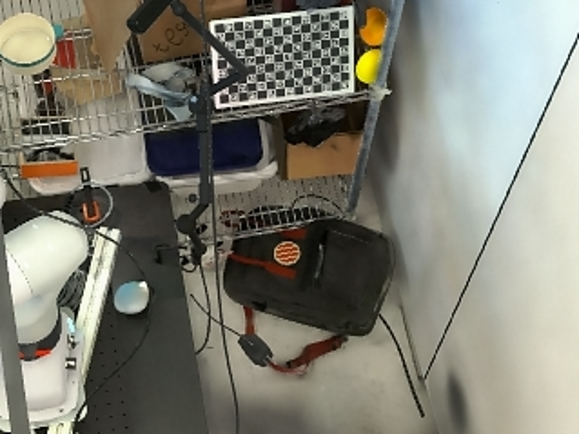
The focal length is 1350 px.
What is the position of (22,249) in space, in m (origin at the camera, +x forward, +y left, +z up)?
(2.147, 0.425, -0.052)

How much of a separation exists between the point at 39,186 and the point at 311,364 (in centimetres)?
80.2

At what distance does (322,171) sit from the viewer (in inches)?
129.12

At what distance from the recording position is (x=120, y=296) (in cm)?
253.5

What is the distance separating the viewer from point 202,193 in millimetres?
2479

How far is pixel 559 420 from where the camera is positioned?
2.41 meters

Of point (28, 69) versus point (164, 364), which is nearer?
point (164, 364)

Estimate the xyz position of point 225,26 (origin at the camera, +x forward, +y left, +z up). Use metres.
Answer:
(2.762, 0.130, 0.390)

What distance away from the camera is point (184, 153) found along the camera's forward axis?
127.52 inches

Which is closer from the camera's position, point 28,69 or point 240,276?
point 28,69

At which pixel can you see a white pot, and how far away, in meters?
[28,35], 2.902 meters

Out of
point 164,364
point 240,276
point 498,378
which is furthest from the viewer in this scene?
point 240,276

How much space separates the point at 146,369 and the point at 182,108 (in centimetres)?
58.2

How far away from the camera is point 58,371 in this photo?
2388mm

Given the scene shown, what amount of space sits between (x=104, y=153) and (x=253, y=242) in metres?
0.45

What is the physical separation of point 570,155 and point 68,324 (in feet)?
3.07

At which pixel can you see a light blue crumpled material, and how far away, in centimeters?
[175, 69], 287.8 centimeters

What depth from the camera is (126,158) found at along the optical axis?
3260 millimetres

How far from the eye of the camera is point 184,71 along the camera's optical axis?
113.63 inches
